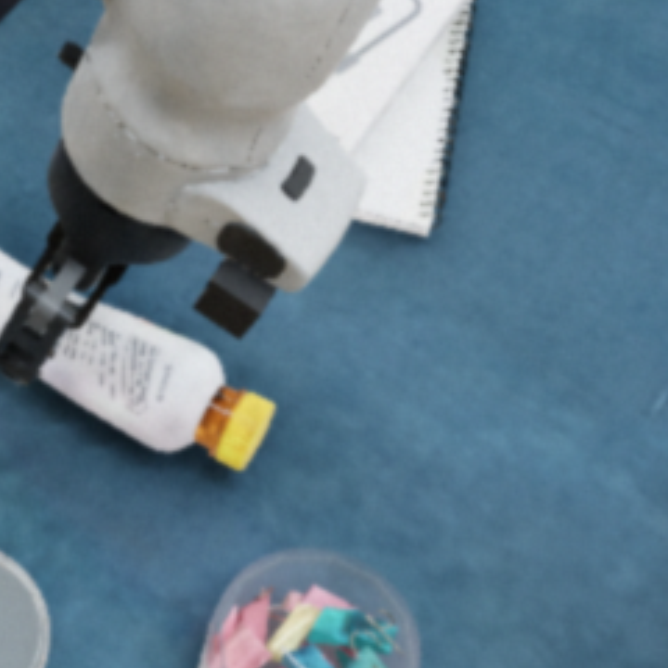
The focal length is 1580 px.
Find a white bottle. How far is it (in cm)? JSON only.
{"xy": [157, 379], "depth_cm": 79.9}
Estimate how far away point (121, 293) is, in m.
0.894
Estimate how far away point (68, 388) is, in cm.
81.5
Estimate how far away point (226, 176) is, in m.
0.629
